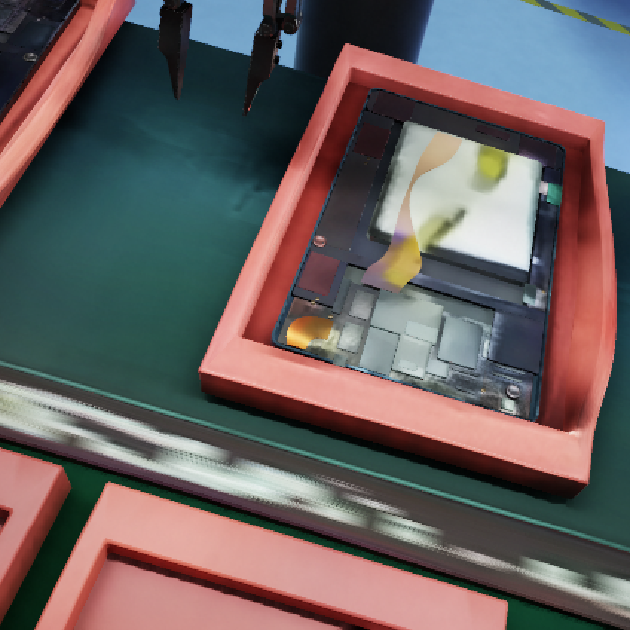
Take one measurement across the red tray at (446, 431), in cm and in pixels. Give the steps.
Physical size: about 24.3 cm
Opposite edges: (266, 215), (616, 319)
Apparent size = sqrt((616 - 266)^2 + (319 - 215)^2) = 365 px
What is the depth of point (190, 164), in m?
0.53
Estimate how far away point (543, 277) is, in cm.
50.2
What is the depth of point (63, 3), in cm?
57.5
